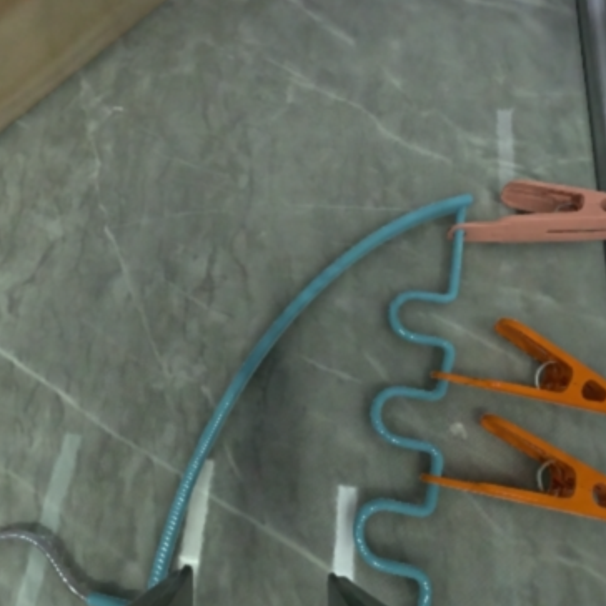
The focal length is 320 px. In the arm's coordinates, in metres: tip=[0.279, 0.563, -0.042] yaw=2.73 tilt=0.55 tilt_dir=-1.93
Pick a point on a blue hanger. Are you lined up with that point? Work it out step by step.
Blue hanger: at (565, 222)
Going straight down, the gripper lands at: (262, 509)
Error right in the picture: about 0.136 m
Error up in the picture: about 0.125 m
Picture right, in the arm's axes = (cos(yaw), sin(yaw)) = (cos(2.73), sin(2.73)) = (-0.916, 0.400)
Picture up, in the arm's axes = (-sin(yaw), cos(yaw)) = (-0.400, -0.916)
Move = error right * picture right + error up * picture up = 0.136 * (-0.916, 0.400) + 0.125 * (-0.400, -0.916) = (-0.175, -0.060) m
New position = tip + move = (0.279, 0.563) + (-0.175, -0.060) = (0.104, 0.503) m
Length of the move = sqrt((-0.175)^2 + (-0.060)^2) = 0.185 m
Lined up (within 0.02 m)? 0.185 >= 0.02, so no
